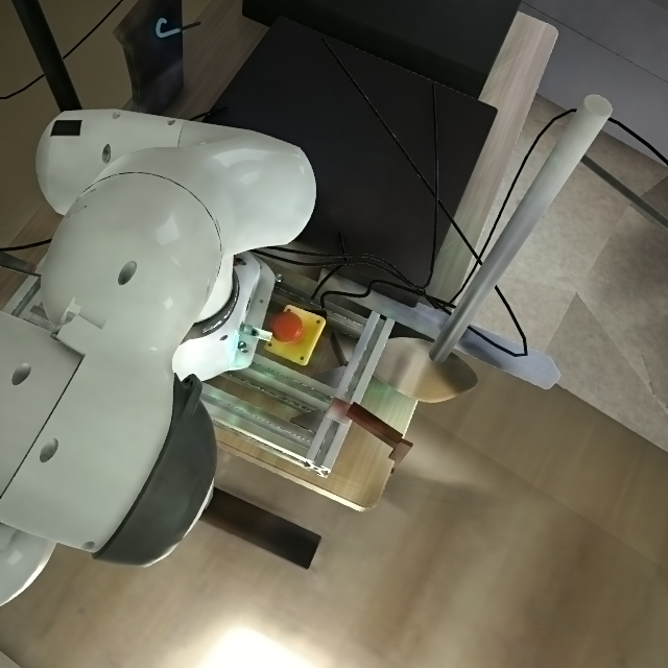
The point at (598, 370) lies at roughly 7 feet from the camera.
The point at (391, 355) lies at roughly 4 feet from the camera.
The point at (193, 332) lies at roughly 3 feet from the camera.
